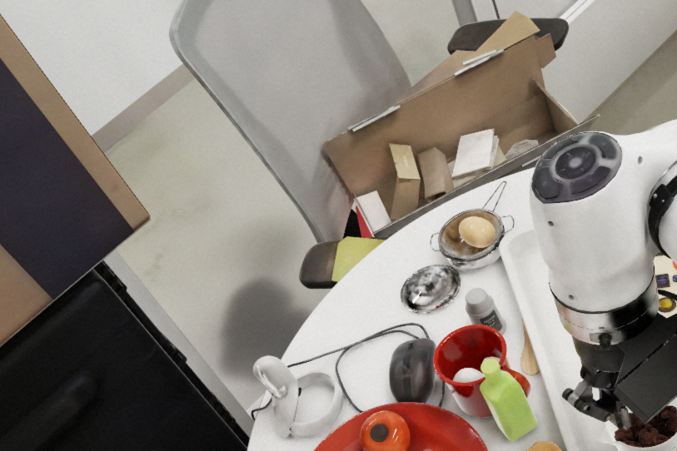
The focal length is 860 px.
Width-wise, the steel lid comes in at 9.2 centimetres.
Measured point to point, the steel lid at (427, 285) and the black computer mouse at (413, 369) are 16.9 centimetres apart.
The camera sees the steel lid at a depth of 123.5 centimetres.
